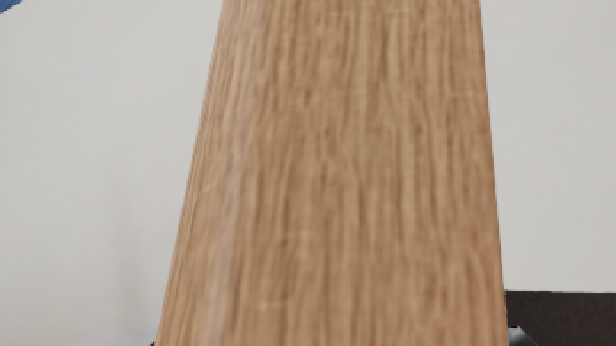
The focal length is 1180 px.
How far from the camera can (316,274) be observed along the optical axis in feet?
0.298

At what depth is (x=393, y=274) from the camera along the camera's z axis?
3.56 inches

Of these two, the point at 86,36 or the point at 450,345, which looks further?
the point at 86,36

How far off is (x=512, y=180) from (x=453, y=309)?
28.2cm

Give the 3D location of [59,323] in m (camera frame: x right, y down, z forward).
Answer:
(-0.089, 0.054, 0.434)

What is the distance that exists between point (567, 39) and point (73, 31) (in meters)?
0.294

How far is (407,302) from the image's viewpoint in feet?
0.290

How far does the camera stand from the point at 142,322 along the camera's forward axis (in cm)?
41.0

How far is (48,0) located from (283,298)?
23.08 inches

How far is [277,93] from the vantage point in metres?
0.107

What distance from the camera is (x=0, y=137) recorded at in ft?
1.846

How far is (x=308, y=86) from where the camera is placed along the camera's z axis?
0.353 ft

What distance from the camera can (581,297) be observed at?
168 mm

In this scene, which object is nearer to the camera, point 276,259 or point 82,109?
point 276,259

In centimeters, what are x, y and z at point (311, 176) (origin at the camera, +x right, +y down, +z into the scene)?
(0.0, 0.0, 9.9)

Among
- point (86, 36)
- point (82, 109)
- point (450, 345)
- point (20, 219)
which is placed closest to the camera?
point (450, 345)

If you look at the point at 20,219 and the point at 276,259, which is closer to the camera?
the point at 276,259

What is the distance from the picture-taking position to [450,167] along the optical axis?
99 millimetres

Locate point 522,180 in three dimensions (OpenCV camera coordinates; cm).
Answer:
(6.7, 0.2, 36.2)

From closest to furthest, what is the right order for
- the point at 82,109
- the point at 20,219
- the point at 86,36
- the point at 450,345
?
1. the point at 450,345
2. the point at 20,219
3. the point at 82,109
4. the point at 86,36

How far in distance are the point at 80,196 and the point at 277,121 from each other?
395 millimetres
